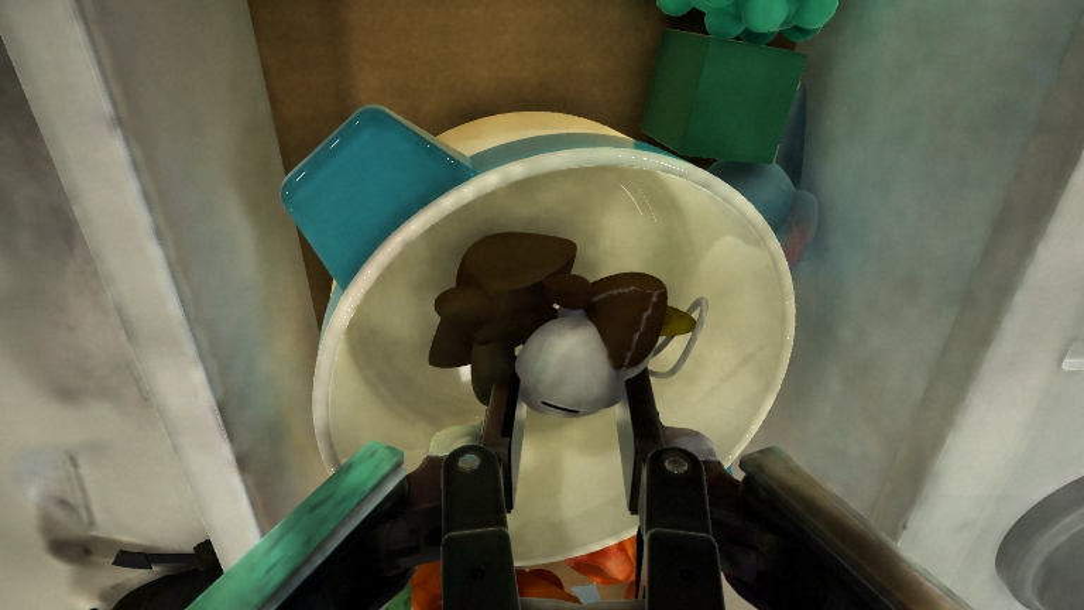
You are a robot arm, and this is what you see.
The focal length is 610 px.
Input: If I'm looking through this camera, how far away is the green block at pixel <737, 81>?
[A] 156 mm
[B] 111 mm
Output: A
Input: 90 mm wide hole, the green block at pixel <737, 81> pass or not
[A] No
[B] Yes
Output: B
